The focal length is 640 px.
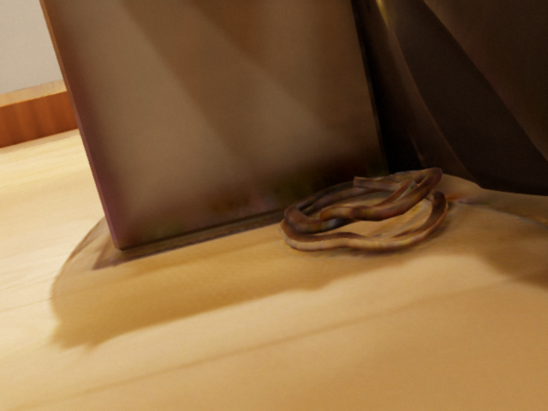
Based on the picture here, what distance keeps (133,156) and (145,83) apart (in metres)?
0.04

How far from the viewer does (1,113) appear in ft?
4.26

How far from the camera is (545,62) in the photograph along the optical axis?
0.24m

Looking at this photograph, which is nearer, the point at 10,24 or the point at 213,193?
the point at 213,193

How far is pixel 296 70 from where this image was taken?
1.144 ft

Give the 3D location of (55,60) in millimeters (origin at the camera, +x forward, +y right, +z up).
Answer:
(1540, -529, 351)

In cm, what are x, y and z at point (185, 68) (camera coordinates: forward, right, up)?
(34.4, -4.8, 7.4)

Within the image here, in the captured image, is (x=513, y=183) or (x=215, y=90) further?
(x=215, y=90)

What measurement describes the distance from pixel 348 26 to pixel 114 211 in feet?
0.54

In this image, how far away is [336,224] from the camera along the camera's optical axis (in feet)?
0.94

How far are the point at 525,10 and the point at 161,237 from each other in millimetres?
224

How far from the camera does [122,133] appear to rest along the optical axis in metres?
0.35

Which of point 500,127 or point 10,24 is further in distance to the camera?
point 10,24

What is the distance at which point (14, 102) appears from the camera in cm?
113.3

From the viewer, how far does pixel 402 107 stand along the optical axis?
35.0 centimetres

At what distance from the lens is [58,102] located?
1.31 metres

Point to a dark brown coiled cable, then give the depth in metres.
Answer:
(428, 179), 0.295 metres

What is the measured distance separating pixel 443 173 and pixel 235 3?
146 mm
